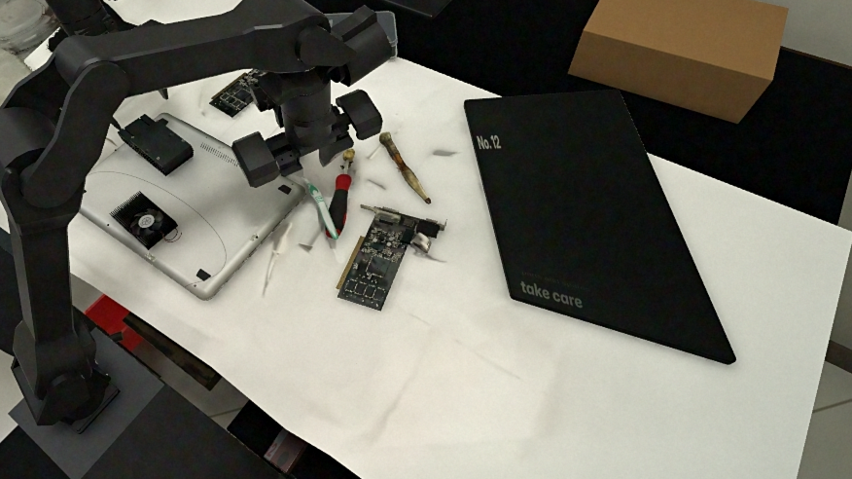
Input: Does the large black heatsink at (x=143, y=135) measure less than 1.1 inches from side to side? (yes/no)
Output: no
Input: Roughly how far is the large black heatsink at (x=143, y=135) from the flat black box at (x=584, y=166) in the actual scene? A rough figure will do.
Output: 28 inches
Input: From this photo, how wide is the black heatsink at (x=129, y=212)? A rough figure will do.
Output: 2 inches
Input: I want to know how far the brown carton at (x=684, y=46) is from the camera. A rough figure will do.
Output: 31 inches
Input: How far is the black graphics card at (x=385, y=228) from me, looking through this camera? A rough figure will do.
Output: 29 inches
